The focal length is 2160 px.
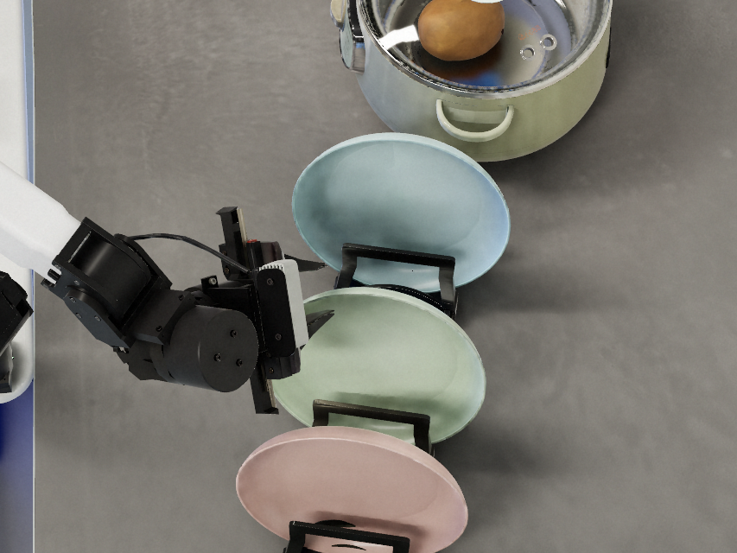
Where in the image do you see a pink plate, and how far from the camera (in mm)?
[388, 502], 1850 mm

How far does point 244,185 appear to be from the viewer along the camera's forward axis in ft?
6.80

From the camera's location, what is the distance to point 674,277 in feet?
6.66

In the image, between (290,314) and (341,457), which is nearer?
(290,314)

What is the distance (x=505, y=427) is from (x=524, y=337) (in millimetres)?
93

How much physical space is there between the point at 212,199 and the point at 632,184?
40.4 cm

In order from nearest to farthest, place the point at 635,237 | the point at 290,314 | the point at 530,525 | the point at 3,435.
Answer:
the point at 290,314, the point at 530,525, the point at 635,237, the point at 3,435

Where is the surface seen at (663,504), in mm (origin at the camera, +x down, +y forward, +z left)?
(203, 1925, -264)

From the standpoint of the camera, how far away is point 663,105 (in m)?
2.12

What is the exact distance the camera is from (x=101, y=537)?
6.258ft

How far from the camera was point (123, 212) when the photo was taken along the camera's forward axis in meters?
2.06

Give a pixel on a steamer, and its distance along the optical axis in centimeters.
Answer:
[531, 132], 202.4 centimeters

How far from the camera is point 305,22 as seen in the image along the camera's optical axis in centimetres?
216.0

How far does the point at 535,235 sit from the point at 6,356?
1.668ft

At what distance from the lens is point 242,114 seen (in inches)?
83.07

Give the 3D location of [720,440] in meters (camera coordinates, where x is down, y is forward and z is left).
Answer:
(0.148, 1.954, -0.319)

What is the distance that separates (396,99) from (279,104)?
149 mm

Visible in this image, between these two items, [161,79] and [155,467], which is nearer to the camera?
[155,467]

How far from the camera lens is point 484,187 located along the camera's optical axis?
1.93 m
